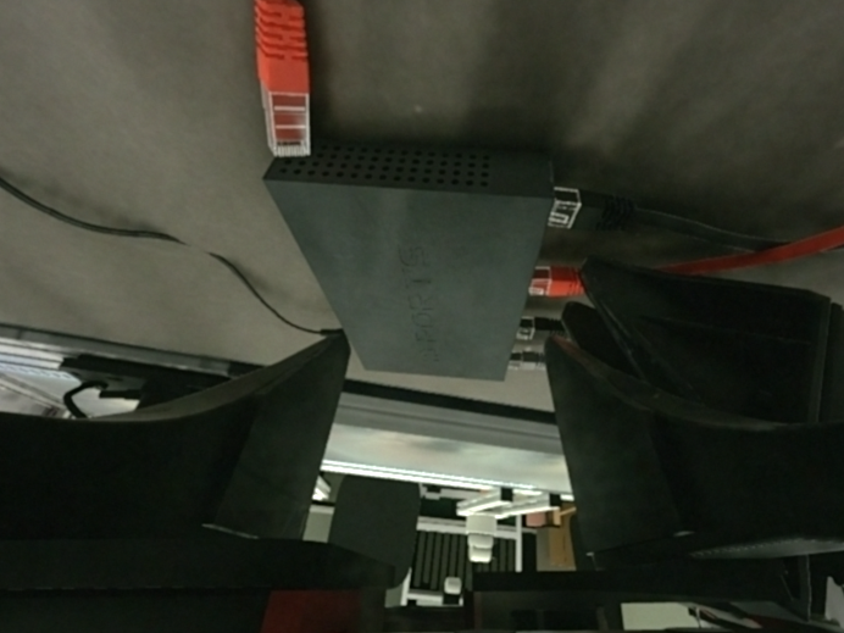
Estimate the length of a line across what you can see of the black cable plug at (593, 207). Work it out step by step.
True span ≈ 1.4 cm
Endpoints: (590, 230), (596, 191)
Span in the image = √((596 - 590)² + (230 - 191)²) = 39 px
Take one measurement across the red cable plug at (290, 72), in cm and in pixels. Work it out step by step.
True span ≈ 1.5 cm
Endpoints: (258, 74), (308, 71)
Span in the image = √((308 - 258)² + (74 - 71)²) = 50 px
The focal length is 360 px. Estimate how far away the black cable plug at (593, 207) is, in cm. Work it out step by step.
Distance = focal length × true span / span in the image = 360 × 1.4 / 39 = 12.9 cm
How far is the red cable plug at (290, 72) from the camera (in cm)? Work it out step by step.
Distance = focal length × true span / span in the image = 360 × 1.5 / 50 = 10.8 cm
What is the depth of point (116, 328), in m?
0.29
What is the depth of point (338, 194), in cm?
12.4
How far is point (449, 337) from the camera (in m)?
0.20
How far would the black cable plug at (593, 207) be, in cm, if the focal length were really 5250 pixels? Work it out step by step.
Distance = focal length × true span / span in the image = 5250 × 1.4 / 39 = 188.5 cm
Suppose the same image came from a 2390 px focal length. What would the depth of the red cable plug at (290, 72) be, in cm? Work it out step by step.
Distance = focal length × true span / span in the image = 2390 × 1.5 / 50 = 71.7 cm
